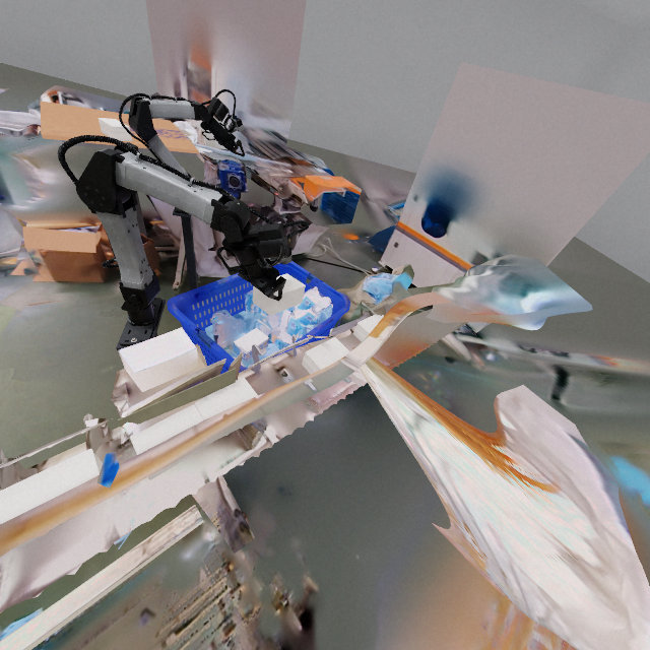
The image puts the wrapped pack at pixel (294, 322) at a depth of 1363 mm.
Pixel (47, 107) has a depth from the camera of 1547 mm.
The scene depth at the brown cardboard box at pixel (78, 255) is 1892 mm.
